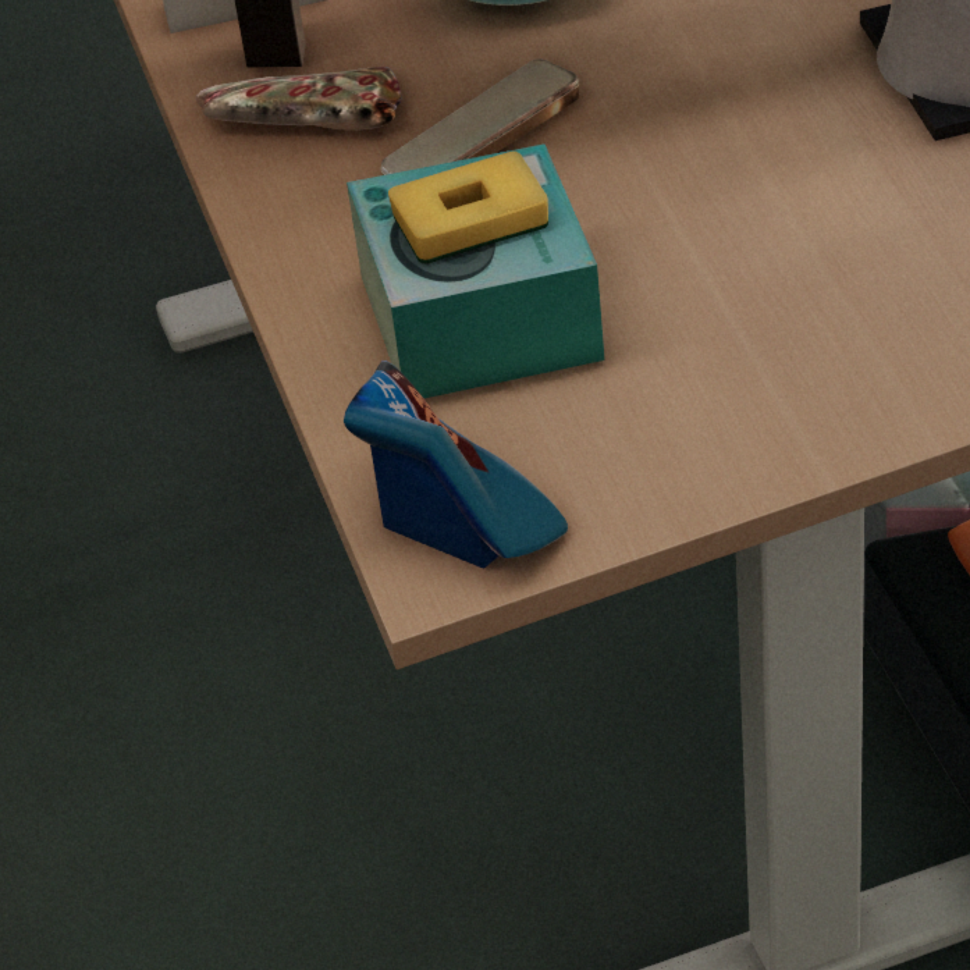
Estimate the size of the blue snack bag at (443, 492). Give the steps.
Real span ≈ 15.2 cm
Endpoints: (346, 410), (519, 556)
Span in the image = √((519 - 346)² + (556 - 410)²) = 226 px
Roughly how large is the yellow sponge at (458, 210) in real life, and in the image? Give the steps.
Real span ≈ 10.5 cm
Endpoints: (400, 228), (539, 186)
Span in the image = √((539 - 400)² + (228 - 186)²) = 145 px
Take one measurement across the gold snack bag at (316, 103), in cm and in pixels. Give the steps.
Real span ≈ 16.0 cm
Endpoints: (203, 114), (402, 95)
Span in the image = √((402 - 203)² + (114 - 95)²) = 200 px
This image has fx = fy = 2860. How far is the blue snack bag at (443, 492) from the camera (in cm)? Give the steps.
Depth = focal length · real span / span in the image = 2860 · 15.2 / 226 = 192.4 cm
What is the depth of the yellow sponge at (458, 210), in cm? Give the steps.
Depth = focal length · real span / span in the image = 2860 · 10.5 / 145 = 207.1 cm
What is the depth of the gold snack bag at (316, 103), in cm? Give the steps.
Depth = focal length · real span / span in the image = 2860 · 16.0 / 200 = 228.8 cm
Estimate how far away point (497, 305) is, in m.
2.034
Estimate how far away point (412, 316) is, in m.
2.022
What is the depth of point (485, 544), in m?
1.946
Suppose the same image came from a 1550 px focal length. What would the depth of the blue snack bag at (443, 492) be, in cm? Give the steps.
Depth = focal length · real span / span in the image = 1550 · 15.2 / 226 = 104.2 cm
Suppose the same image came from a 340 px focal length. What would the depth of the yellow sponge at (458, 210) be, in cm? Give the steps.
Depth = focal length · real span / span in the image = 340 · 10.5 / 145 = 24.6 cm
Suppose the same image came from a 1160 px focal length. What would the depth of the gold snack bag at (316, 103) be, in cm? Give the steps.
Depth = focal length · real span / span in the image = 1160 · 16.0 / 200 = 92.8 cm
